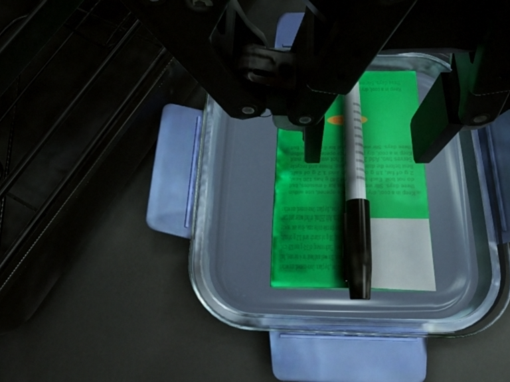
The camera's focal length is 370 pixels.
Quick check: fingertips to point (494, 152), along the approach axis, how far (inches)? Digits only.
1.6
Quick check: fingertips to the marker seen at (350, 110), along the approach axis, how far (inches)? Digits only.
1.1
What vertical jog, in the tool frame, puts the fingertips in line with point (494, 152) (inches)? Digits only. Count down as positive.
-0.5
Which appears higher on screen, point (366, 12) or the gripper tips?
Point (366, 12).
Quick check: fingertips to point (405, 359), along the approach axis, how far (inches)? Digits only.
1.9
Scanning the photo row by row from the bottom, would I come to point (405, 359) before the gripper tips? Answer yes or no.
Yes.
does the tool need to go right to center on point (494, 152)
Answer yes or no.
Yes.
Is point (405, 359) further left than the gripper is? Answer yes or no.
No.
